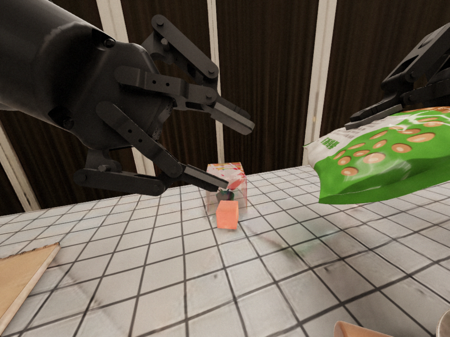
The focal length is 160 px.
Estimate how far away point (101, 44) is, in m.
0.11
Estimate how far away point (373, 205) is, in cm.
30.1
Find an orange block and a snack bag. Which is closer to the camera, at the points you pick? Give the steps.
Orange block: pixel (224, 211), depth ≈ 25.1 cm
Snack bag: pixel (424, 149), depth ≈ 8.1 cm
Comparison: 8.1 < 25.1
Closer: snack bag
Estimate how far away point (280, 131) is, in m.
0.79
